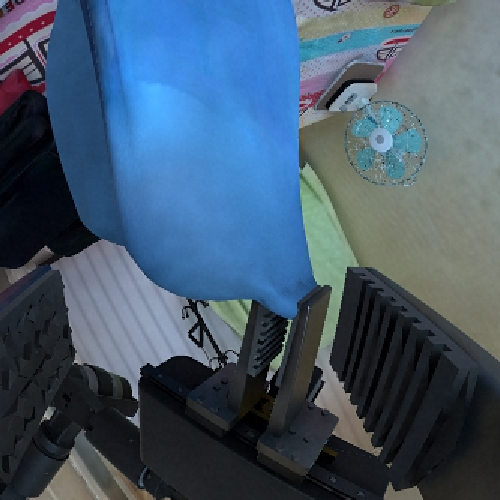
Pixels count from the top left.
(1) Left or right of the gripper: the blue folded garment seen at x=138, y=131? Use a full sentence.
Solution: Relative to the gripper, the blue folded garment seen at x=138, y=131 is on the left.
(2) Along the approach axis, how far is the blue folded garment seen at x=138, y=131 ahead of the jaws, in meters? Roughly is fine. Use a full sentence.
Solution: Along where the gripper points, the separation between its tips and the blue folded garment seen at x=138, y=131 is 0.04 meters.
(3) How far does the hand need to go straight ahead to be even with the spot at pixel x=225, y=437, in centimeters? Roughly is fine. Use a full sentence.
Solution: The along-axis distance from the fingertips to the spot at pixel x=225, y=437 works out to 5 centimeters.
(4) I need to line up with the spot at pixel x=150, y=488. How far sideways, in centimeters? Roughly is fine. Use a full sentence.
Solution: The side-to-side move that centers the gripper on the spot at pixel x=150, y=488 is 6 centimeters to the left.
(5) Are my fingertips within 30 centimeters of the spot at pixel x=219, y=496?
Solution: yes
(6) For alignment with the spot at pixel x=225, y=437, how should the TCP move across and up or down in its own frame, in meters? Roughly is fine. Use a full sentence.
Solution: To line the gripper up with the spot at pixel x=225, y=437 in its own frame, it should move 0.01 meters to the right and 0.09 meters down.
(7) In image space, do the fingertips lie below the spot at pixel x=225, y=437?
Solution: No.
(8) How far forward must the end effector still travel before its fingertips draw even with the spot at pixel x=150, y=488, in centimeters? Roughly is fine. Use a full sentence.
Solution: To be level with the spot at pixel x=150, y=488, the gripper must still advance 15 centimeters.
